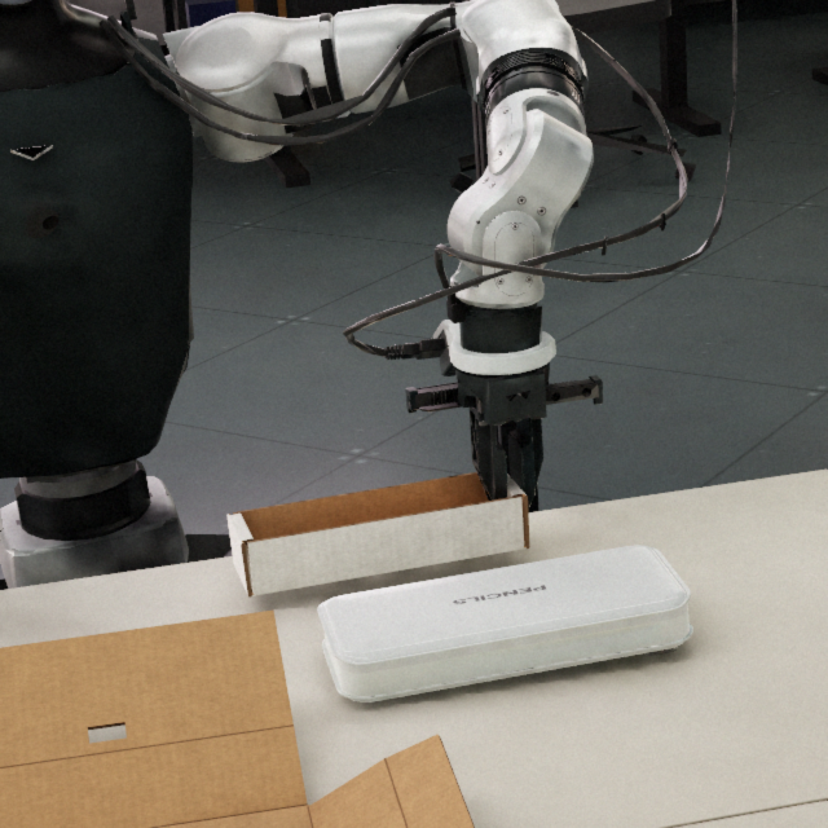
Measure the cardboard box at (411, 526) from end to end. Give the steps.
Actual span: about 18.3 cm
Edge pixels: (233, 556), (527, 507)
Span in pixels = sqrt((527 - 233)^2 + (556 - 507)^2) = 298 px
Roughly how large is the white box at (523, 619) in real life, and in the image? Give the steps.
Actual span: about 20.6 cm
Edge pixels: (323, 653), (690, 592)
Span in pixels = sqrt((690 - 323)^2 + (653 - 592)^2) = 372 px
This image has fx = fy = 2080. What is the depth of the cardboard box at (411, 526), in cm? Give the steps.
Distance = focal length * actual span / span in pixels = 2080 * 18.3 / 298 = 127.7 cm
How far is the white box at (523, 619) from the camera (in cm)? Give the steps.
Distance = focal length * actual span / span in pixels = 2080 * 20.6 / 372 = 115.2 cm
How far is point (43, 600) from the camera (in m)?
1.30
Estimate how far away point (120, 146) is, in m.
1.33
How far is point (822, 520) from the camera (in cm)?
132.6
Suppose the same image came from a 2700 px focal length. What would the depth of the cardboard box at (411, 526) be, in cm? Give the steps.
Distance = focal length * actual span / span in pixels = 2700 * 18.3 / 298 = 165.8 cm
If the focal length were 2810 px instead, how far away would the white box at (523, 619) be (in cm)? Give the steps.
Distance = focal length * actual span / span in pixels = 2810 * 20.6 / 372 = 155.6 cm
